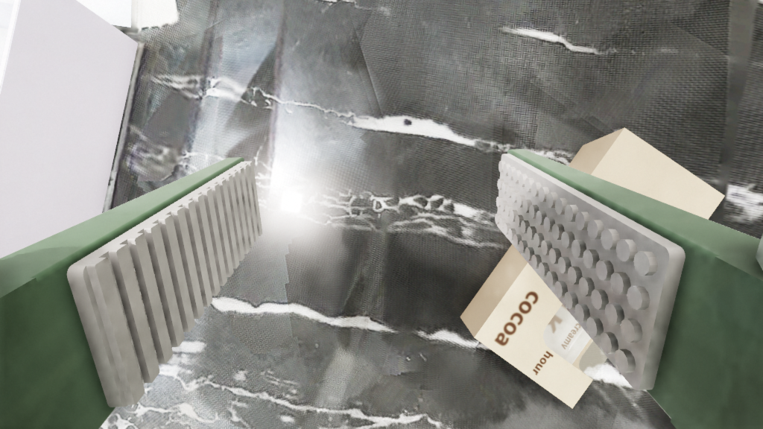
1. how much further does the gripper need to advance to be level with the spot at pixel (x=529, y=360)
0.8 centimeters
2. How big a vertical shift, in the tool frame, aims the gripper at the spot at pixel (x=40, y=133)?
1.2 centimeters up
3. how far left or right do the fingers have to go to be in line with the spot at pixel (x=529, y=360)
5.9 centimeters to the right
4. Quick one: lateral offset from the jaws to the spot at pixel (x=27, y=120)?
13.2 centimeters to the left
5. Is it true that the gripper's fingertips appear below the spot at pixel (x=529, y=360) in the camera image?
no
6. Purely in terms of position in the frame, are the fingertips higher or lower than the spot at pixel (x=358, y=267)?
higher
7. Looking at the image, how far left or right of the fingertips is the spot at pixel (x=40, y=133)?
13.2 centimeters to the left
